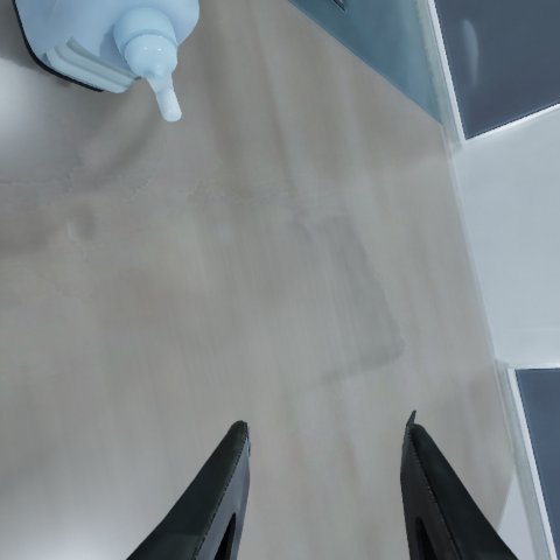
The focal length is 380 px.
Question: To get the tool pointing straight at the spot at pixel (x=50, y=68), which way do I go and by how much?
Answer: 16.2cm left, 7.7cm up

Question: what sideways move puts the gripper in line with the spot at pixel (x=110, y=22)?
Answer: 11.3cm left

Question: What forward distance along the tool axis separates the fingertips from the spot at pixel (x=50, y=68)?
Answer: Around 17.5cm

Question: Is the gripper currently to the right of the spot at pixel (x=35, y=47), so that it must move left?
Answer: Yes

Question: After going 7cm forward, am I still short of the spot at pixel (x=35, y=47)?
Answer: Yes

Question: Camera frame question: should the TCP go up or down to point at the spot at pixel (x=35, y=47)?
Answer: Up

